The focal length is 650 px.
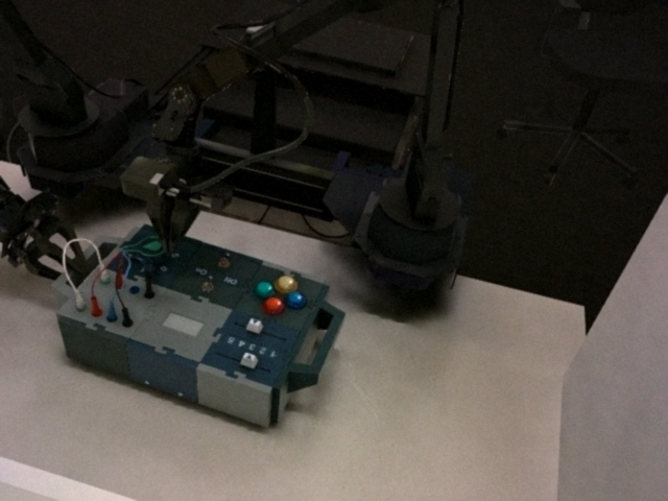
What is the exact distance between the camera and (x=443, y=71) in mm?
802

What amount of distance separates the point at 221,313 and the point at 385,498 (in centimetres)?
32.2

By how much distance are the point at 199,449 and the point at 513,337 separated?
512 mm

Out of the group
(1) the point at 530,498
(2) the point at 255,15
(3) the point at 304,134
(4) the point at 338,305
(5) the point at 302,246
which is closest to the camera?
(3) the point at 304,134

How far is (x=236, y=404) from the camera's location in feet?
2.75

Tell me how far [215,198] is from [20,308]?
0.36 meters

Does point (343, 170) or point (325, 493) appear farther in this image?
point (343, 170)

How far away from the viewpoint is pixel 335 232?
127.4 centimetres

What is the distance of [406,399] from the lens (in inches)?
36.01

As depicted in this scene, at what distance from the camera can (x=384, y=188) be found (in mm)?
984

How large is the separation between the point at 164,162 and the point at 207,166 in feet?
1.24

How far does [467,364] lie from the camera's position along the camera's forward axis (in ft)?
3.20

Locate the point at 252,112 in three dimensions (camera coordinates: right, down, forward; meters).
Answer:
(-0.173, -0.293, 1.368)

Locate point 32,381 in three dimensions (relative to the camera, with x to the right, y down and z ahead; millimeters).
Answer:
(-404, 176, 868)

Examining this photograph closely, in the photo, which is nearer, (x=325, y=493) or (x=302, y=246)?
(x=325, y=493)

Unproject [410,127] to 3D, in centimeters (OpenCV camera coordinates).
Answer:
(19.1, -30.5, 160.8)

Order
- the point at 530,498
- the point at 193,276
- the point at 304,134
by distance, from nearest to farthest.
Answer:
the point at 304,134 → the point at 530,498 → the point at 193,276

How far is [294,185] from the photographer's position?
1.17 metres

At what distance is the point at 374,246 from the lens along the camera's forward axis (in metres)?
0.99

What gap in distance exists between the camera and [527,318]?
106.1 centimetres

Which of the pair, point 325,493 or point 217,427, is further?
point 217,427

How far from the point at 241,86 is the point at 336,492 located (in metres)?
0.95

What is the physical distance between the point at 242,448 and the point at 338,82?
947 millimetres
